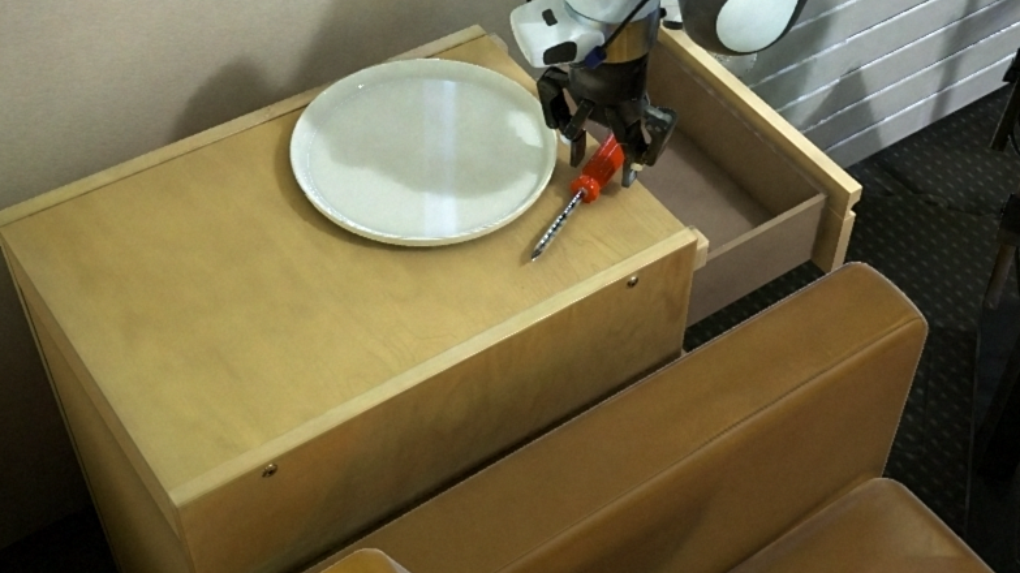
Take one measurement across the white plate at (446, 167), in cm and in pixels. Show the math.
Physical span ≈ 26.3 cm
Opposite edges: (290, 152), (557, 152)
Apparent span = 557 − 290 = 267 px
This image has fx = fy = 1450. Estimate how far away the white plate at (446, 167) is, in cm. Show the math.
Depth = focal length × physical span ÷ apparent span = 1450 × 26.3 ÷ 267 = 142.8 cm
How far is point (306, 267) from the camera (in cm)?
135.4
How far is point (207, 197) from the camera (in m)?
1.41
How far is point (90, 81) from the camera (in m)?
1.46
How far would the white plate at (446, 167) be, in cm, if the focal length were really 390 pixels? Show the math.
Depth = focal length × physical span ÷ apparent span = 390 × 26.3 ÷ 267 = 38.4 cm
